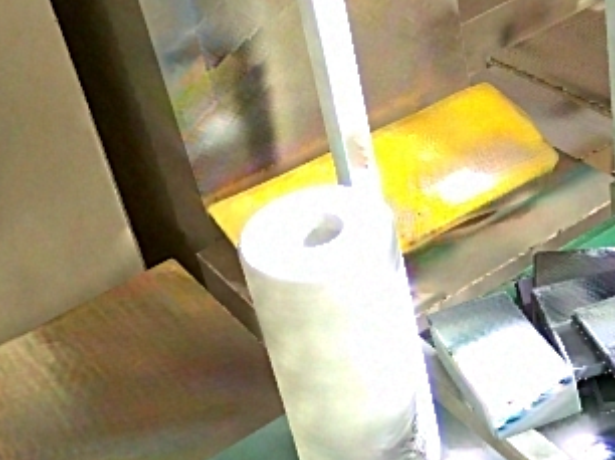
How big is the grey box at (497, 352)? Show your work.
Physical size ≈ 18.2 cm
Endpoints: (464, 302), (545, 423)
Apparent size = √((545 - 464)² + (423 - 302)²) = 146 px
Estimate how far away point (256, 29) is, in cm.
193.8
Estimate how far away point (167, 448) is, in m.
1.596
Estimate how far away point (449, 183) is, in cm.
192.0
